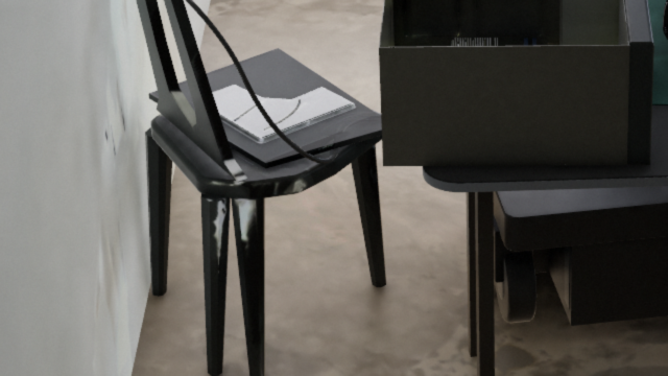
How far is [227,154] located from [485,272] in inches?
26.29

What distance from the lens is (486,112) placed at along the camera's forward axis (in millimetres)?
3354

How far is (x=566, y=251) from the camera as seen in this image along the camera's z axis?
4186 mm

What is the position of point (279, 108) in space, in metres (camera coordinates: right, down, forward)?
(-0.105, -0.153, 4.238)

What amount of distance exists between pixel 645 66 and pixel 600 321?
1.035 metres

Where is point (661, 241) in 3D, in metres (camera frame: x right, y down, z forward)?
(0.617, 0.101, 4.162)

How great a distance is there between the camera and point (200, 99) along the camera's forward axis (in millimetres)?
3958

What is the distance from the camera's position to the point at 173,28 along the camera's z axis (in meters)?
3.905

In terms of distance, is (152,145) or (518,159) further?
(152,145)

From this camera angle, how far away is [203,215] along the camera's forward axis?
4.069 meters

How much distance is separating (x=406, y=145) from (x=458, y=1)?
0.409 m

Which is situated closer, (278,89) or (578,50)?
(578,50)

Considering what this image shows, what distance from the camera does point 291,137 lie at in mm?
4145

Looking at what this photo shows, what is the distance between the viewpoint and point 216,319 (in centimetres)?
415.5

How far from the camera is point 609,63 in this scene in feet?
10.826

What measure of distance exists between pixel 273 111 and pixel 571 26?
0.863 m

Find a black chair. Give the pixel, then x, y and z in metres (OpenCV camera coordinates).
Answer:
(245,182), at (-0.161, -0.010, 4.029)

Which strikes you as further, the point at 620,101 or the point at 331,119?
the point at 331,119
